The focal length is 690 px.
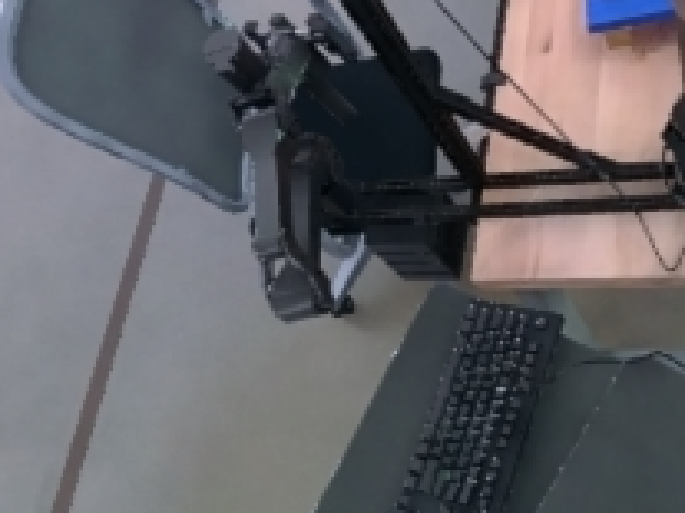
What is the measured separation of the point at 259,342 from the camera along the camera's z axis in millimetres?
2400

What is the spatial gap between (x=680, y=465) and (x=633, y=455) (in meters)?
0.06

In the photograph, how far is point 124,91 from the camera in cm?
171.2

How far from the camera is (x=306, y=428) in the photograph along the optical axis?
2170 mm

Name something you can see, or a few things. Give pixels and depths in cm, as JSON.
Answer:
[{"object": "keyboard", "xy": [461, 425], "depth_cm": 93.8}, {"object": "board", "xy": [617, 11], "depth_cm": 109.4}]

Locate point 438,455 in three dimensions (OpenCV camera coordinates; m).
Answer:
(0.130, 0.273, 0.937)

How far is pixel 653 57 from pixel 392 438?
2.478ft

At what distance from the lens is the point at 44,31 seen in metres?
1.64

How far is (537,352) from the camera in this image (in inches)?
36.45

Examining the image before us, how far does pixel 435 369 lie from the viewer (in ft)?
3.41

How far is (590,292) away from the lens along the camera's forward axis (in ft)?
6.15

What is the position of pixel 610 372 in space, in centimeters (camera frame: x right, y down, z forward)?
(36.5, 15.5, 89.0)

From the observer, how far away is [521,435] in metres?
0.89
